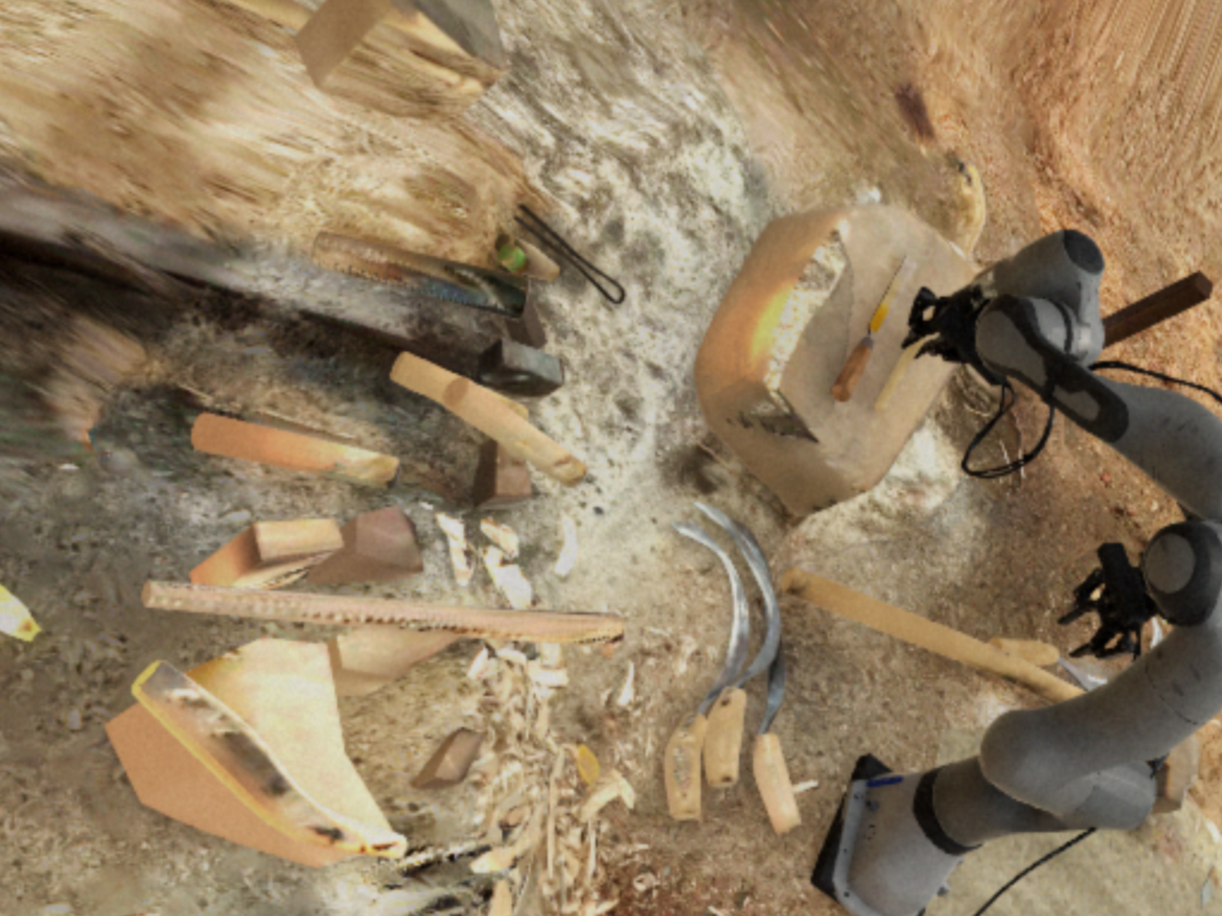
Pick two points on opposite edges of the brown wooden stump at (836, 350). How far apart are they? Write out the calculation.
Actual size: about 33.6 cm
Edges: (732, 281), (927, 412)
Size in the image = sqrt((927 - 732)^2 + (412 - 281)^2) = 235 px
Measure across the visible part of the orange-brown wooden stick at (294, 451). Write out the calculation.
Actual size: about 24.8 cm
Edges: (191, 429), (398, 473)
Size in the image = sqrt((398 - 191)^2 + (473 - 429)^2) = 212 px
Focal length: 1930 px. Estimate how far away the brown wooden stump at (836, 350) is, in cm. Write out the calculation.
Depth = focal length * actual size / size in the image = 1930 * 33.6 / 235 = 275.9 cm
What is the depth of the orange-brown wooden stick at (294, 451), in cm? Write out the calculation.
Depth = focal length * actual size / size in the image = 1930 * 24.8 / 212 = 225.8 cm
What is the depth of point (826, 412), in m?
2.570
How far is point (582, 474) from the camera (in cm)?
236.7
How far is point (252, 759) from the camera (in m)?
1.916
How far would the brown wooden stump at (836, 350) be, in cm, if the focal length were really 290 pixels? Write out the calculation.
Depth = focal length * actual size / size in the image = 290 * 33.6 / 235 = 41.5 cm
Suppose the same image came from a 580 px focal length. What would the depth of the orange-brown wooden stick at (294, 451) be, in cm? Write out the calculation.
Depth = focal length * actual size / size in the image = 580 * 24.8 / 212 = 67.8 cm
